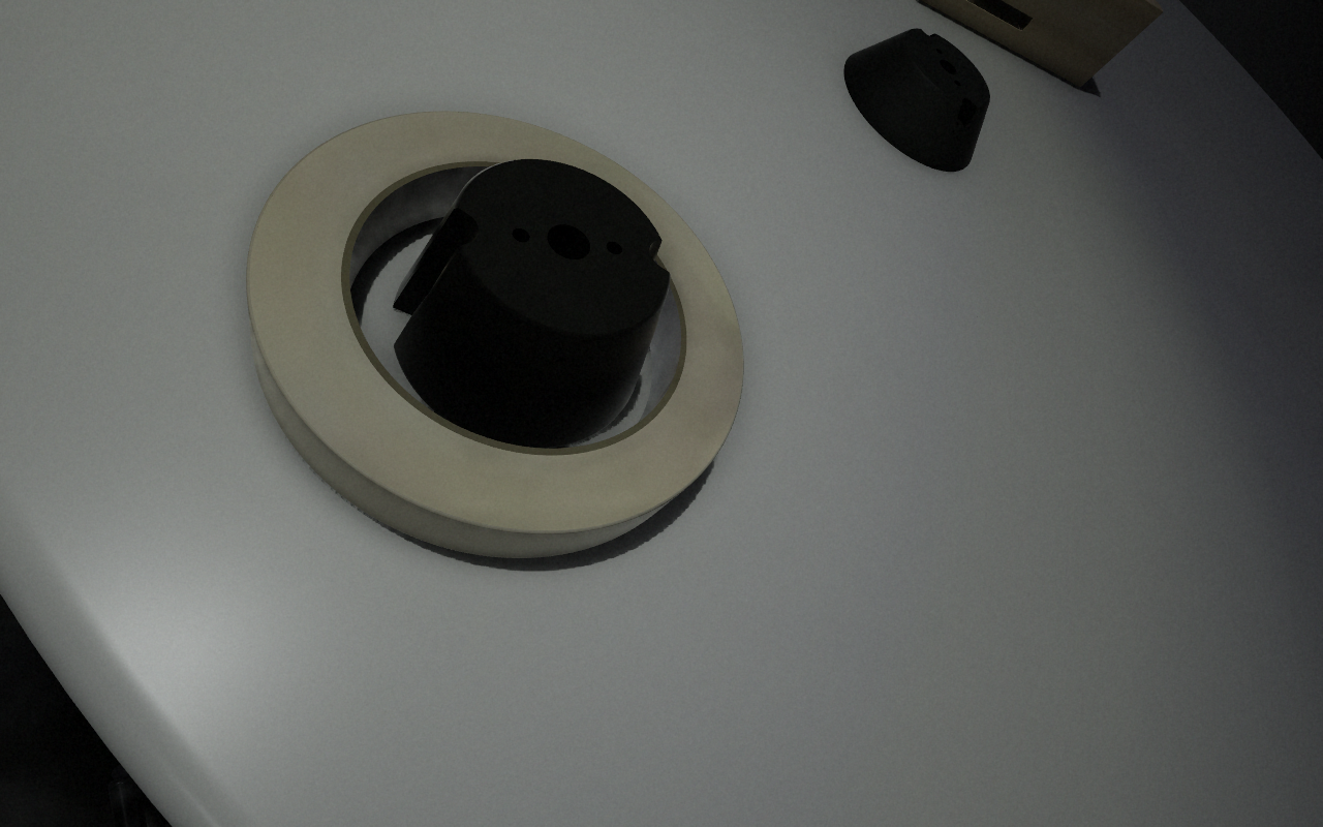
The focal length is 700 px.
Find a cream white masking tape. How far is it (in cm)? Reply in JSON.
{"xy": [299, 333], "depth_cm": 13.4}
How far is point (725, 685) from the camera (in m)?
0.16
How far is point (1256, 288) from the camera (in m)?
0.41
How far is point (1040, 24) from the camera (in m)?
0.40
